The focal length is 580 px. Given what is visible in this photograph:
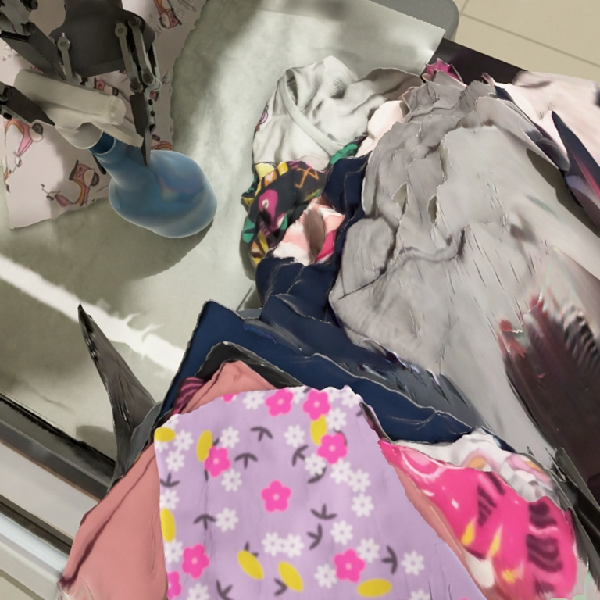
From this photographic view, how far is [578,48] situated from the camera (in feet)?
4.949

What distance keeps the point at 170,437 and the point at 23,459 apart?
291mm

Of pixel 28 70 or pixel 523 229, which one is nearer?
pixel 28 70

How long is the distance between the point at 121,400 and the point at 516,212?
0.357 meters

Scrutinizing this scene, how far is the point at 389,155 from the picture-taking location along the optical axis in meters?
0.507

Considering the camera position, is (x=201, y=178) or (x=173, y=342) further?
(x=173, y=342)

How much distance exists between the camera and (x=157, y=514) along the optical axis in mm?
370

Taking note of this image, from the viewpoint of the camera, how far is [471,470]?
0.367m

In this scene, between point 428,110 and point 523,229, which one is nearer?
point 523,229

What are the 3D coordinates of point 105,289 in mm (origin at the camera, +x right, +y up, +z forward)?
(-230, 12, 685)

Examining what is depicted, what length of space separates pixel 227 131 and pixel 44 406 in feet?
1.252

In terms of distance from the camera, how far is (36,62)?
38.7cm

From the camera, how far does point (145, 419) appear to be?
0.486m

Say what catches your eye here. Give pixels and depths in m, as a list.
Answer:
- navy garment (287, 302): 0.476 m
- blue bottle (141, 194): 0.546 m
- bright pink patterned garment (506, 541): 0.349 m

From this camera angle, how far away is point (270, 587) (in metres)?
0.345

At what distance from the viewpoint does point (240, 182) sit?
2.213ft

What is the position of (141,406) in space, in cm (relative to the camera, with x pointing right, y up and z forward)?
(-13.9, -9.4, 51.1)

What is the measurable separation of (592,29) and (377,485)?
1584 mm
